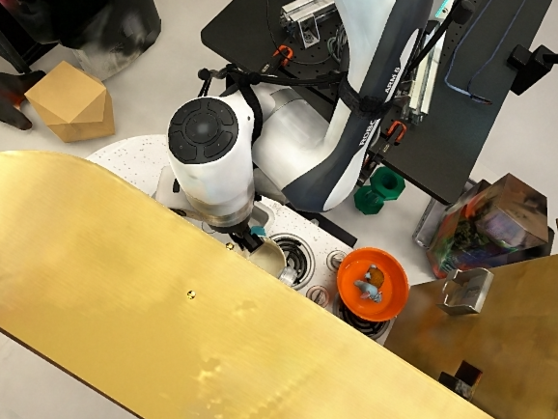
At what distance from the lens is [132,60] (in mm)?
1529

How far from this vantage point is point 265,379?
12.83 inches

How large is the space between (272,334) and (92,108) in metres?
1.227

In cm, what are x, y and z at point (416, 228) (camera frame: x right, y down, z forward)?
(58.8, 8.2, 146.9)

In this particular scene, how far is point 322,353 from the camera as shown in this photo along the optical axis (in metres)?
0.339

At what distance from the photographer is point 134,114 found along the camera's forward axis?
4.836ft

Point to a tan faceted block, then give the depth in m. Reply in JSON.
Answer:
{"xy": [77, 112], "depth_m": 1.255}

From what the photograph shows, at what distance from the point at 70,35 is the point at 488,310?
4.630 feet

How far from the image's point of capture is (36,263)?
1.095ft

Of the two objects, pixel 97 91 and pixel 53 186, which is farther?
pixel 97 91

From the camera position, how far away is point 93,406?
3.757 ft

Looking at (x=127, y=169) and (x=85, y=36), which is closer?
(x=127, y=169)

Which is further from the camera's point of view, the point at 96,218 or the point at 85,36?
the point at 85,36

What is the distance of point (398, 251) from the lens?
1.436 meters

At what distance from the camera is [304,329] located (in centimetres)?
34.4

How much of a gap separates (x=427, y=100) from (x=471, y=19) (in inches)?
13.36

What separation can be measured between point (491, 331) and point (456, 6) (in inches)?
15.99

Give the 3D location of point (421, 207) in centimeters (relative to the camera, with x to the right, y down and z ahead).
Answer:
(62.7, -0.8, 151.4)
